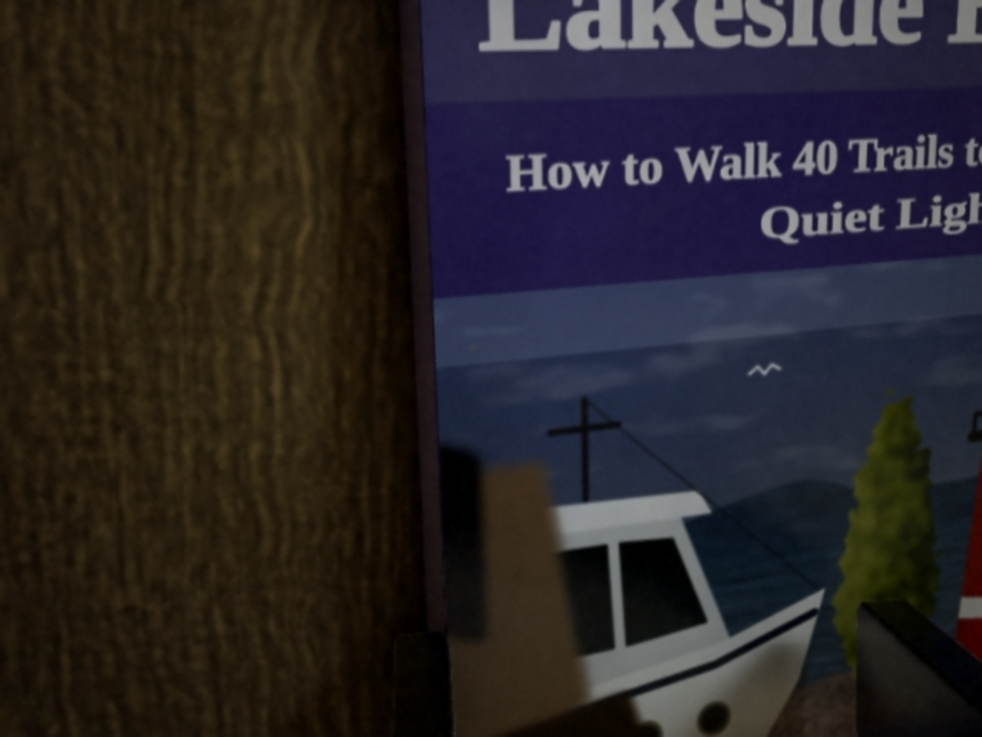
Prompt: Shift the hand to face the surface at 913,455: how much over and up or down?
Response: Right: 41mm, up: 30mm

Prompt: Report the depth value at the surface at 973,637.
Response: Roughly 182mm

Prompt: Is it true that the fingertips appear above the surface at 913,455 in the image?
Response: No

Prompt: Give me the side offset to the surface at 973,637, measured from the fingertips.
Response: Right: 54mm

